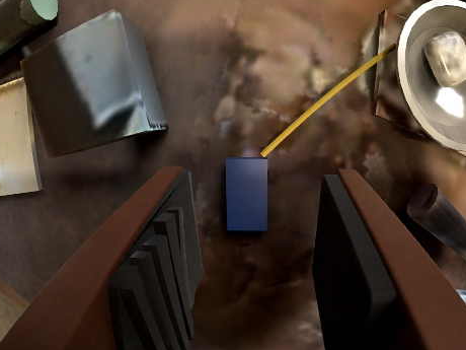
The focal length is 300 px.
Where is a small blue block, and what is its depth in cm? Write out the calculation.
Location: (243, 183)
Edge pixels: (246, 157), (246, 230)
Apparent size = 230 − 157 = 73 px
Physical size ≈ 1.8 cm
Distance = focal length × physical size / apparent size = 300 × 1.8 / 73 = 7.4 cm
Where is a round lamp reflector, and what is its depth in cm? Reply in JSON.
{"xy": [435, 80], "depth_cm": 6.6}
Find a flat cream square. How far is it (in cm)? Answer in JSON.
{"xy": [2, 130], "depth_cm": 6.6}
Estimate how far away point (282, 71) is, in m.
0.070
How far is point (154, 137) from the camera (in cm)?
7.3
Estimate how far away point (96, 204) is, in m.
0.077
